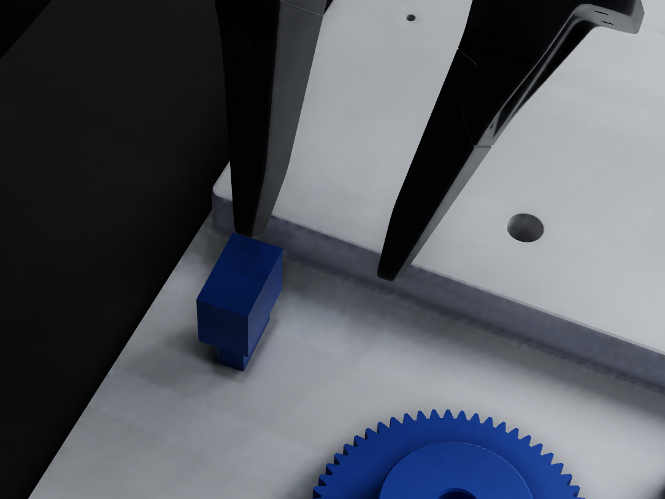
Give me the depth of the wide blue plug located at x=249, y=287. Reply in plain English.
The distance from the camera to the wide blue plug located at x=249, y=287 comes out to 32.6 cm.
For this image, determine the depth of point x=329, y=24. Reply in plain English.
The camera is separated from point x=329, y=24 by 39.9 cm.
What's the camera's distance to point x=338, y=482? Reply in plain English.
The range from the camera to point x=338, y=482 is 31.4 cm.
Please report the distance between the lens and point x=630, y=247. Reply in plain English.
Point x=630, y=247 sits 35.4 cm from the camera.
